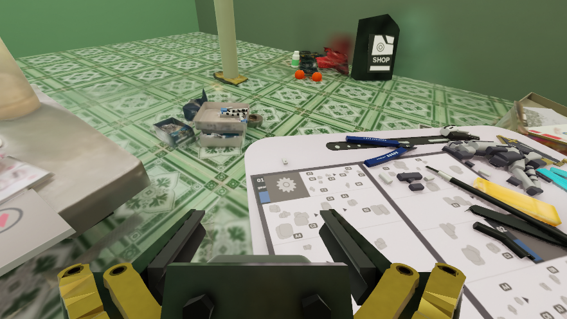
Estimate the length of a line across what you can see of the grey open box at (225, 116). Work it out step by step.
Physical span ≈ 21.1 cm
Edge pixels: (195, 116), (248, 116)
Apparent span = 248 − 195 = 53 px
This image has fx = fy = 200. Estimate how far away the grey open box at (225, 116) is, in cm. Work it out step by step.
Depth = focal length × physical span / apparent span = 200 × 21.1 / 53 = 79.6 cm
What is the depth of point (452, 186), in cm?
30.4
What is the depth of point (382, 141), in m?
0.37
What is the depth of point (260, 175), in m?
0.30
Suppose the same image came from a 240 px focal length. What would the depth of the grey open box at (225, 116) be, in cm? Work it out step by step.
Depth = focal length × physical span / apparent span = 240 × 21.1 / 53 = 95.5 cm
